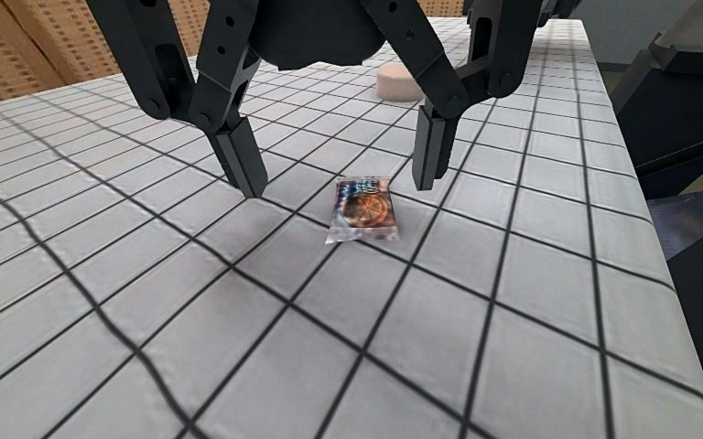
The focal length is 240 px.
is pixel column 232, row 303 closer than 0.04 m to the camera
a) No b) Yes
a) No
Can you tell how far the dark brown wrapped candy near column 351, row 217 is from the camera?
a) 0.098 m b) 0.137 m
b) 0.137 m
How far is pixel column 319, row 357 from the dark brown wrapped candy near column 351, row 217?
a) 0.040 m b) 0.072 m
b) 0.072 m
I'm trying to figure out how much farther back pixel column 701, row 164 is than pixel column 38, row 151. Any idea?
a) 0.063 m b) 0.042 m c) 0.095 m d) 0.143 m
d) 0.143 m
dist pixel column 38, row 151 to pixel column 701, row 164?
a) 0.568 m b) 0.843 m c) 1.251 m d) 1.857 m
b) 0.843 m
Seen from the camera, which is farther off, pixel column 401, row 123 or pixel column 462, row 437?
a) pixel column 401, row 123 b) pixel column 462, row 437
a) pixel column 401, row 123
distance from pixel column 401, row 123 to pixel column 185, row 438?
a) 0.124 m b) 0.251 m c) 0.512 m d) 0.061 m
b) 0.251 m
